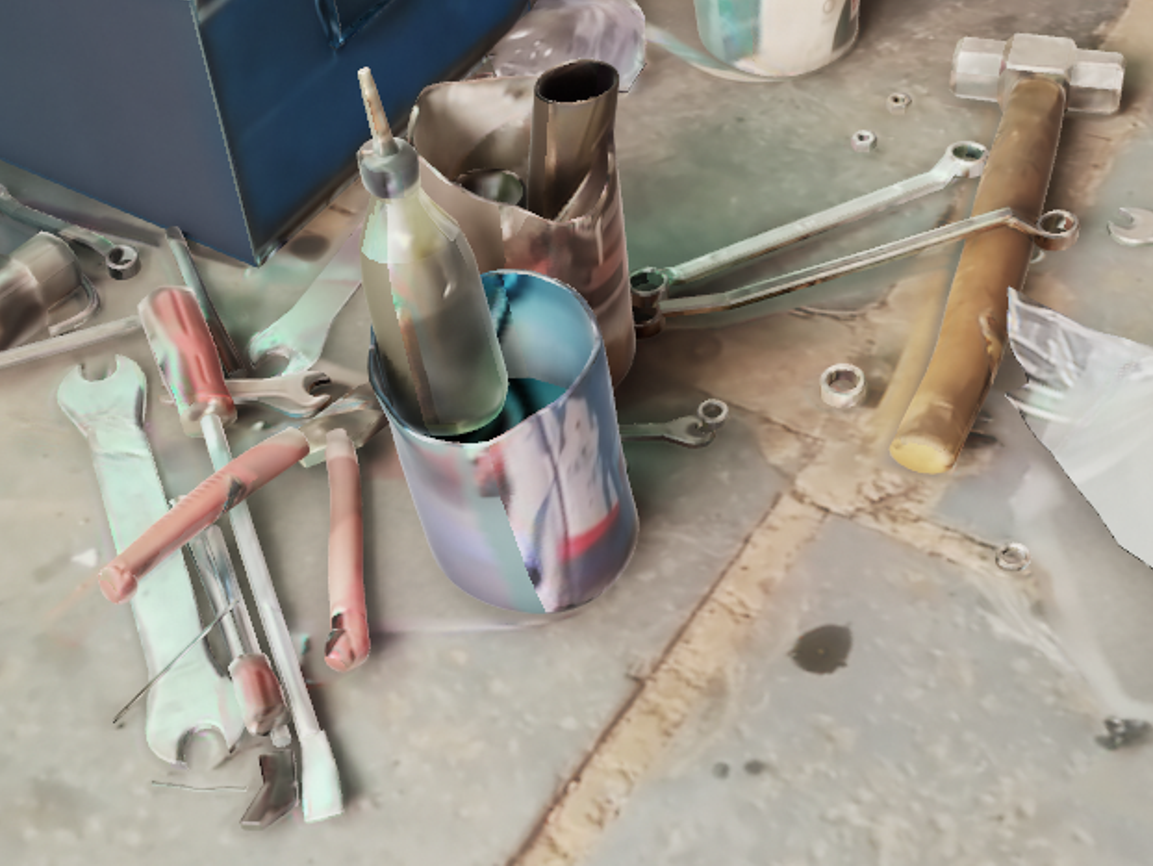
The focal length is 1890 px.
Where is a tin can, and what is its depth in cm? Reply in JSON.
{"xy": [532, 523], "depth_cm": 78.2}
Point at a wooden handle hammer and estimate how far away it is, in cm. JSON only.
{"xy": [1076, 80], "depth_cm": 102.3}
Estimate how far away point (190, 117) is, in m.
0.98
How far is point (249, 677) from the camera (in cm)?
79.9
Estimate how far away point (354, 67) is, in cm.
104.5
